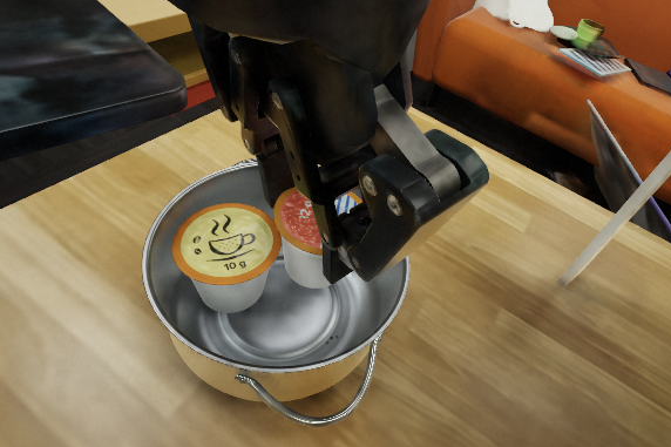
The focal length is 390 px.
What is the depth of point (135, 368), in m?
0.185
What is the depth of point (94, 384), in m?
0.177
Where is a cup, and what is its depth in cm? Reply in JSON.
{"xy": [249, 241], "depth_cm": 19.4}
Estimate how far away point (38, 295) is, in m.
0.198
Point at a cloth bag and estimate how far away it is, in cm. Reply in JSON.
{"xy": [524, 2], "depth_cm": 166.3}
